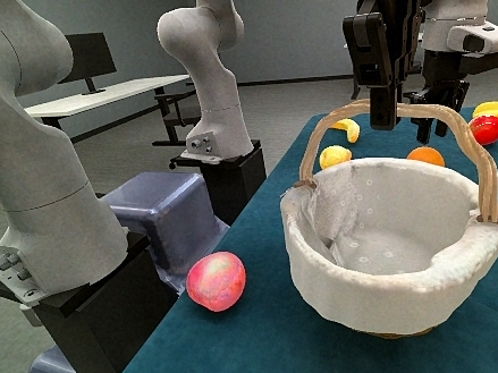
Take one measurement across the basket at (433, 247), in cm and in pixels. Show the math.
Real size ≈ 20.5 cm
Opposite edges: (324, 116), (452, 311)
Size in the image = √((452 - 324)² + (311 - 116)²) = 233 px
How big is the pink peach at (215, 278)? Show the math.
Real size ≈ 7.2 cm
Opposite edges: (193, 266), (241, 292)
Size in the image = √((241 - 193)² + (292 - 266)²) = 55 px
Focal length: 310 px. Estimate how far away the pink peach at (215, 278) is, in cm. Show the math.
Depth = focal length × real size / size in the image = 310 × 7.2 / 55 = 40.6 cm
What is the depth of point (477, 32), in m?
0.452
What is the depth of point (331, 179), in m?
0.403
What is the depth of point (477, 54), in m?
0.460
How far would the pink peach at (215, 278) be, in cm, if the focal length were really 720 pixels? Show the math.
Depth = focal length × real size / size in the image = 720 × 7.2 / 55 = 94.3 cm
